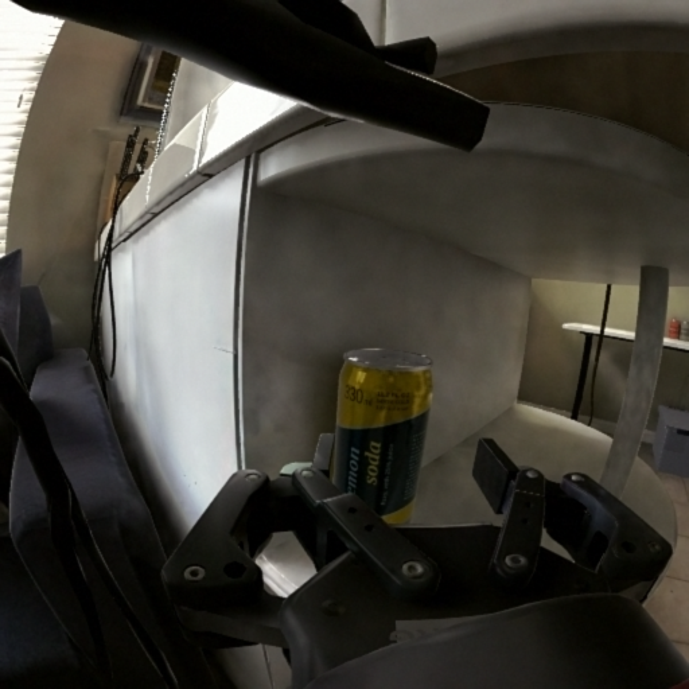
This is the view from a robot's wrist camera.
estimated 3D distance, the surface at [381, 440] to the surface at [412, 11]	196 mm
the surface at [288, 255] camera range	192 mm
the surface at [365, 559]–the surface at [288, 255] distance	164 mm
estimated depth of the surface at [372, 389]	179 mm
